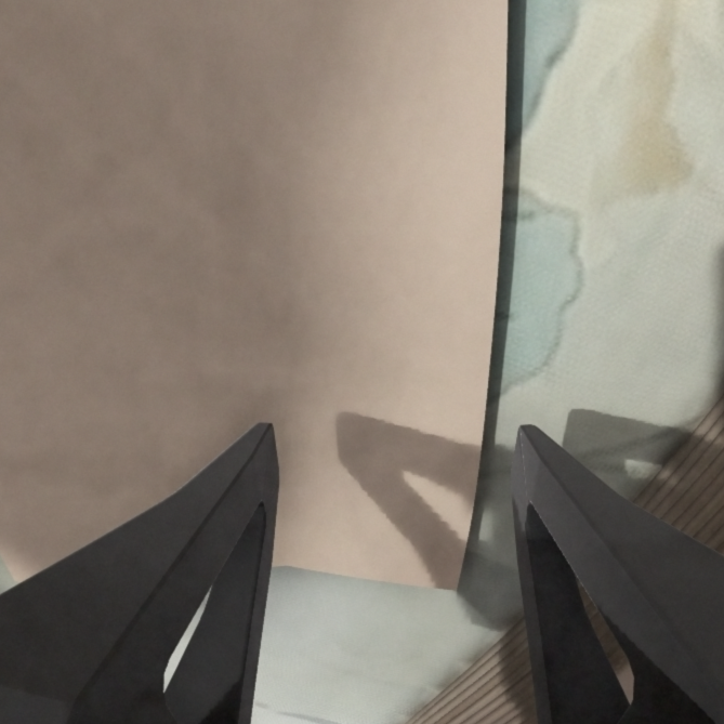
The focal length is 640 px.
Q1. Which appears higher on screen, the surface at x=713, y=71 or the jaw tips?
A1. the surface at x=713, y=71

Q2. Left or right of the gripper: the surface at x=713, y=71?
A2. right

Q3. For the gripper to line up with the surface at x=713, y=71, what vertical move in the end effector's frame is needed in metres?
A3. up: 0.068

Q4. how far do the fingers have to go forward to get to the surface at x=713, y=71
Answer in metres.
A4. 0.021

